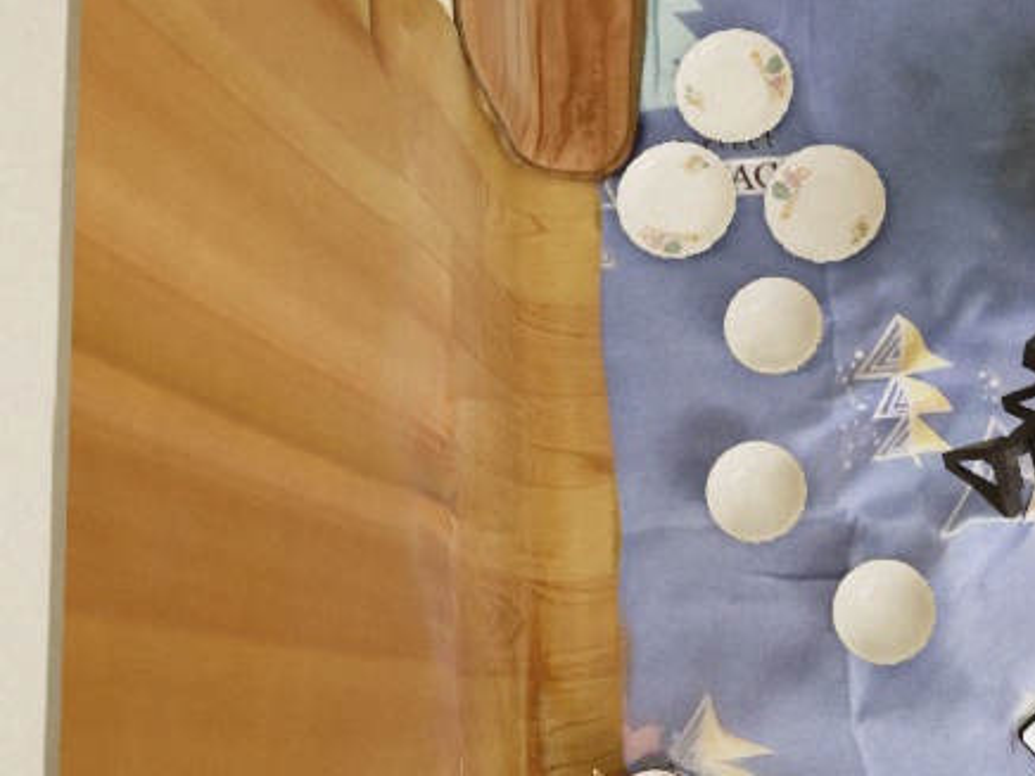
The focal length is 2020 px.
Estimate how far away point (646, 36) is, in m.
1.98
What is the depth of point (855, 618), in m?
1.80
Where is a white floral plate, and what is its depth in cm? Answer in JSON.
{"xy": [746, 84], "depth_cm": 195.0}
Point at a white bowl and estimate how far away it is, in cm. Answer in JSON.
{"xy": [893, 592], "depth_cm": 180.4}
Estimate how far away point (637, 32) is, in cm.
197.7
